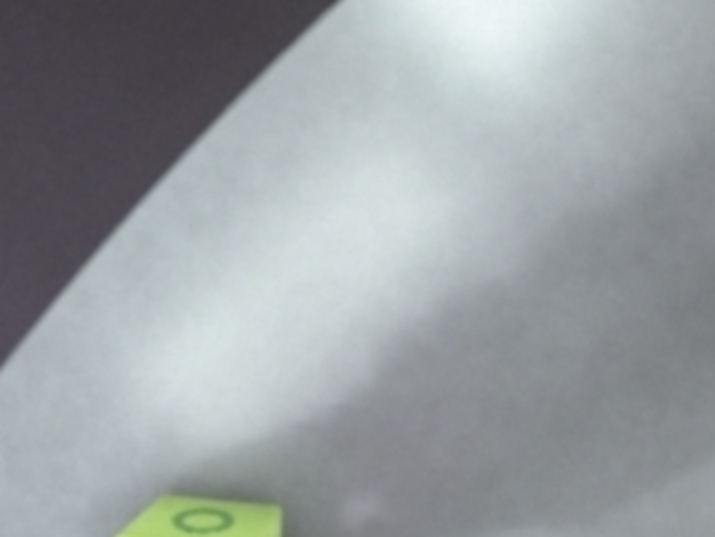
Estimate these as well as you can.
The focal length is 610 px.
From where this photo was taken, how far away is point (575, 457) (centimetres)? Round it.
14 cm, roughly.
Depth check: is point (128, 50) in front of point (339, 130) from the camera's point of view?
no
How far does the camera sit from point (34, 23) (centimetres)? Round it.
Estimated at 93 cm.
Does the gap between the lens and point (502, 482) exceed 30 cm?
no
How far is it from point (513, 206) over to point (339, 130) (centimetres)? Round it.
Just about 4 cm.
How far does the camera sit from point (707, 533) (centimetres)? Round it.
I'd say 13 cm.
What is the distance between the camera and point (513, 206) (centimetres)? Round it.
Roughly 14 cm from the viewpoint.
